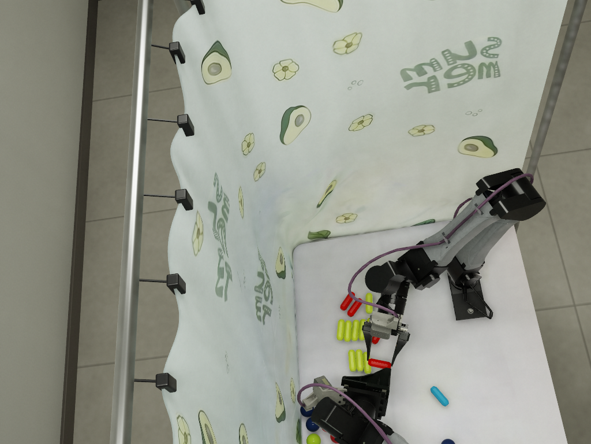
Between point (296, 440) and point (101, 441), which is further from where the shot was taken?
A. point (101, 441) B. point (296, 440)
A
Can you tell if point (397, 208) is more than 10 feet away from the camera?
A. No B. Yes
A
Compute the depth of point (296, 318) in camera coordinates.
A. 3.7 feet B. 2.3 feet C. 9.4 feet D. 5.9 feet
D
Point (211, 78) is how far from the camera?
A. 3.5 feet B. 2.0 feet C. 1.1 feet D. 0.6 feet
A
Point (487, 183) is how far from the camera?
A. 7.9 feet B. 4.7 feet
B
